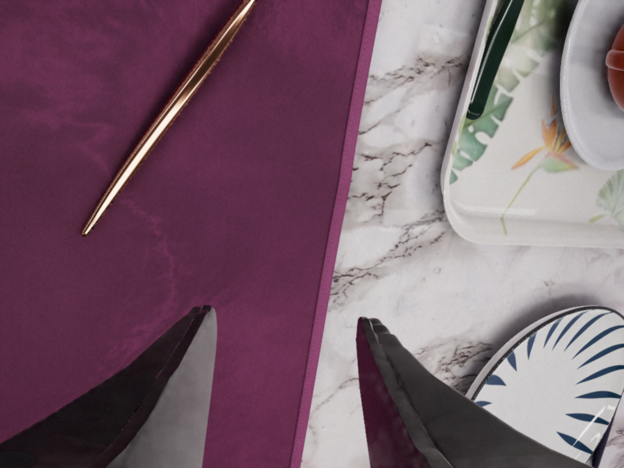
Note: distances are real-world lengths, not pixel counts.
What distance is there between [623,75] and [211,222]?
0.263 meters

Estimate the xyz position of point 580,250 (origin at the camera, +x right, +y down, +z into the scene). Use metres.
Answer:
(0.209, 0.013, 0.471)

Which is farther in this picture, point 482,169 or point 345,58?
point 482,169

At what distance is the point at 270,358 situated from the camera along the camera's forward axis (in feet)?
1.131

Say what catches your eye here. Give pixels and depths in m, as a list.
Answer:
- copper fork (167, 119): 0.261 m

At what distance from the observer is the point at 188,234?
292mm

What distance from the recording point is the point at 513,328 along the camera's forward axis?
46.0cm

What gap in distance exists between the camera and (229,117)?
0.282 meters

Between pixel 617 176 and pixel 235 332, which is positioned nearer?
pixel 235 332

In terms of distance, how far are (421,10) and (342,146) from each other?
8.3cm

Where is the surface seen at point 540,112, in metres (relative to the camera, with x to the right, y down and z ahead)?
(0.146, -0.078, 0.386)

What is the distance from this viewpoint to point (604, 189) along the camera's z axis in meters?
0.450

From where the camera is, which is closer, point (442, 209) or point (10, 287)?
point (10, 287)

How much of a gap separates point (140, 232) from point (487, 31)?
0.207 m

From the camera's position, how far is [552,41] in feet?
1.213

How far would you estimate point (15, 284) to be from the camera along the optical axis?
0.258m

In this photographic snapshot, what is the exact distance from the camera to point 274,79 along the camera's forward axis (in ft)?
0.943

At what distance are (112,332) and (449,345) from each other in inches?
9.42
